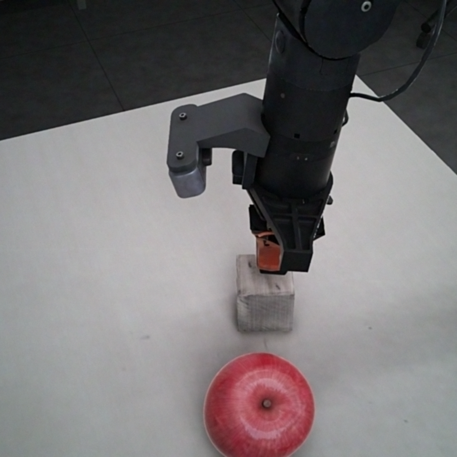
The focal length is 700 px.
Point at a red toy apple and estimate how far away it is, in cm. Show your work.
Position in the image: (247, 408)
Edges: (204, 404), (314, 404)
Size in the image = 314 - 204 = 110 px
Physical size ≈ 7.8 cm
Distance from the camera = focal length × physical size / size in the image = 700 × 7.8 / 110 = 49.6 cm
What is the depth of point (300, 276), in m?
0.655
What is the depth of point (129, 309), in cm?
63.0
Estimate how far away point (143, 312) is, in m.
0.627
